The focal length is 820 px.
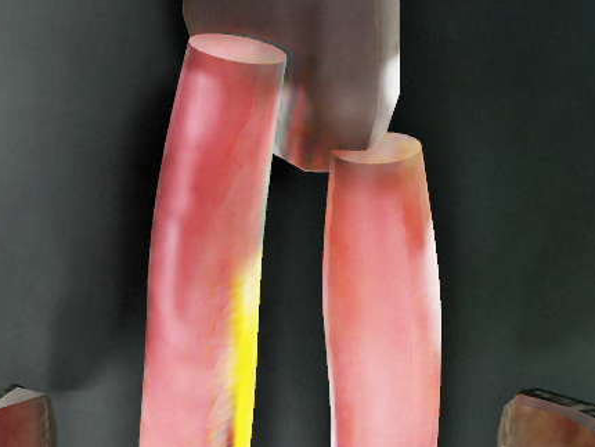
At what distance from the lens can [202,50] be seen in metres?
0.094

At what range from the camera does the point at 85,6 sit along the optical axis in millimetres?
108

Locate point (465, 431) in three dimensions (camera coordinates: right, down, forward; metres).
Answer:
(0.026, 0.033, 0.135)

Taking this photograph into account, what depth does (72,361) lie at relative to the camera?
123 millimetres

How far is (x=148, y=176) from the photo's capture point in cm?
11.6

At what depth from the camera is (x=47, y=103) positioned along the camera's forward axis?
110 millimetres

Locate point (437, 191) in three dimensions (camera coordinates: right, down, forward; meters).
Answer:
(0.021, -0.005, 0.122)

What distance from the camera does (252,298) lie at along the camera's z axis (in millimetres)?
108

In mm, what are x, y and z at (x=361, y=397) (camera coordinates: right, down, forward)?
(9, 24, 116)

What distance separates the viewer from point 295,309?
0.412 feet

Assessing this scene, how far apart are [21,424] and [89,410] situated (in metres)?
0.025

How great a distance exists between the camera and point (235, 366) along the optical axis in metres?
0.109

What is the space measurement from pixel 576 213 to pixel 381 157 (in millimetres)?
37

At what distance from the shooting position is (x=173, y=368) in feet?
0.351
